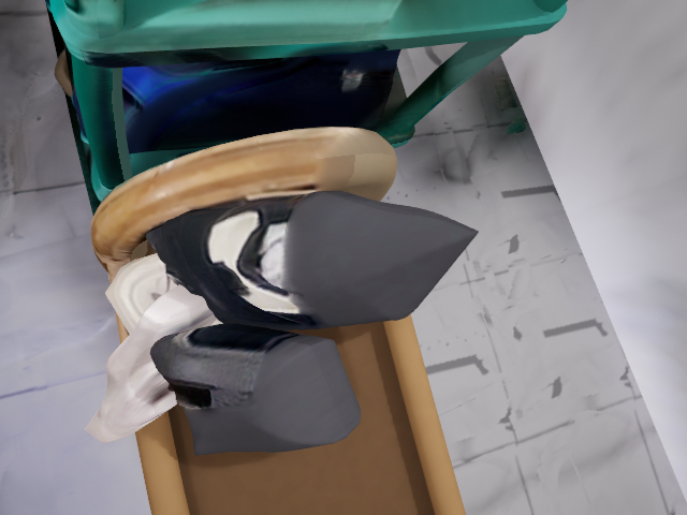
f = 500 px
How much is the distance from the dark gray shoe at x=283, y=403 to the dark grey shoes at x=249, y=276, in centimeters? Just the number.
7.0
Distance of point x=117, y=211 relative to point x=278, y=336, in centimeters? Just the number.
10.6
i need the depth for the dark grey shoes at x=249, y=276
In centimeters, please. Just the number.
23.4
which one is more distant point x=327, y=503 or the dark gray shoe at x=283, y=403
point x=327, y=503
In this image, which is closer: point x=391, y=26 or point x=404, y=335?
point x=391, y=26
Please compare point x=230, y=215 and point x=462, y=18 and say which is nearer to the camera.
point x=230, y=215
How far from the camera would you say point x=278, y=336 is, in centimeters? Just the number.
26.3
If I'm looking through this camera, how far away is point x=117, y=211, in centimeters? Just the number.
25.9
